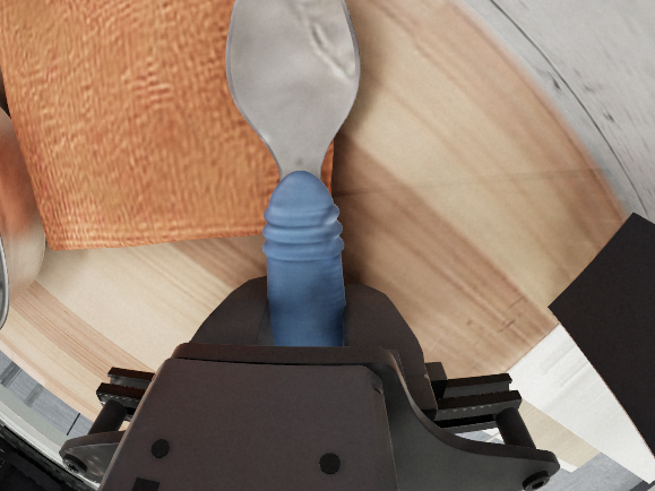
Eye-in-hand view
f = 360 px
Let me know the depth of the blue-handled spoon at (298, 92). Measure in inches. A rough figure will do.
3
Let me know the depth of the surface at (143, 275). Measure in inches. A rough figure will do.
4
Let me know the depth of the surface at (560, 118). Measure in inches. A rough figure will do.
3
Let me know the depth of the surface at (102, 312). Measure in inches. A rough figure will do.
5
Let me know the depth of the surface at (489, 317). Measure in inches. A rough figure will do.
5
Let me know the depth of the surface at (459, 87). Measure in inches. A rough figure will do.
3
